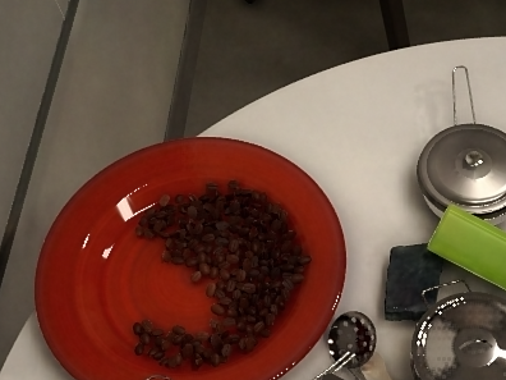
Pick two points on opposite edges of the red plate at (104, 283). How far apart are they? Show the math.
Physical span ≈ 26.0 cm
Edge pixels: (43, 242), (339, 301)
Span in pixels = √((339 − 43)² + (301 − 242)²) = 302 px
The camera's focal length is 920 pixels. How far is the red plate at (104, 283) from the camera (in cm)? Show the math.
Distance from the camera = focal length × physical span ÷ span in pixels = 920 × 26.0 ÷ 302 = 79.2 cm
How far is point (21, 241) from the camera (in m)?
1.055
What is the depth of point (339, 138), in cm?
85.6
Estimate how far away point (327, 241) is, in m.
0.777
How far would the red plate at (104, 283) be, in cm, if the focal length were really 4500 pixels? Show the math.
Distance from the camera = focal length × physical span ÷ span in pixels = 4500 × 26.0 ÷ 302 = 387.4 cm
